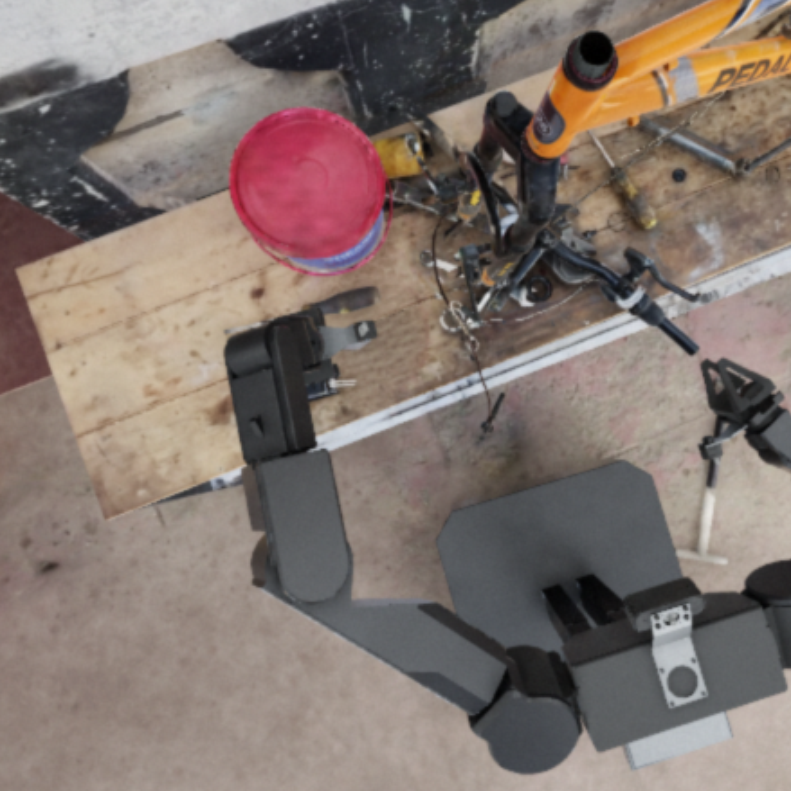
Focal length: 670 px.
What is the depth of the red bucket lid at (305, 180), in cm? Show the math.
True size: about 21.3 cm
Opposite edges: (252, 127), (362, 237)
Size in pixels = sqrt((362 - 252)^2 + (237 - 127)^2) = 156 px
Depth = focal length * true size / size in pixels = 670 * 21.3 / 156 = 91.5 cm
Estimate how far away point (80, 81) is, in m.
0.85
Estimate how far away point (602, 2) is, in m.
1.20
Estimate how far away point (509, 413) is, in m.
2.04
